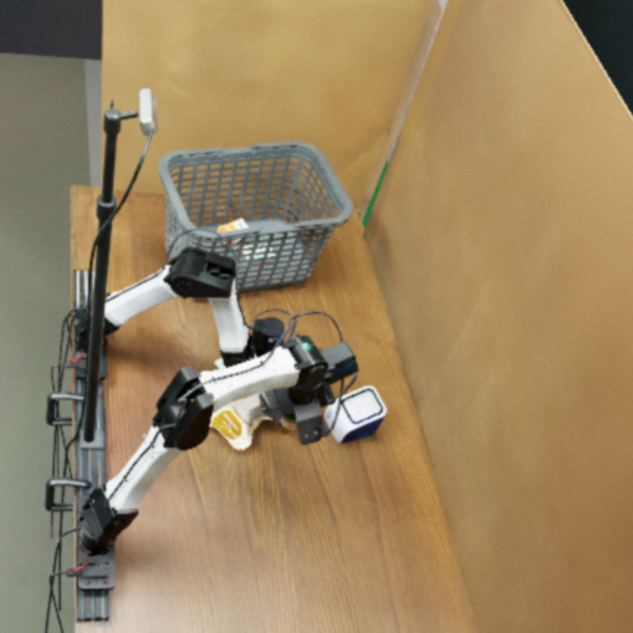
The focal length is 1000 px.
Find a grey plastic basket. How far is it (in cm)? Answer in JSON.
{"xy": [284, 271], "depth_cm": 249.4}
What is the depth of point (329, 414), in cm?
229.1
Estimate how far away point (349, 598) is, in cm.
201.7
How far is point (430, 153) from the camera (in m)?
2.351
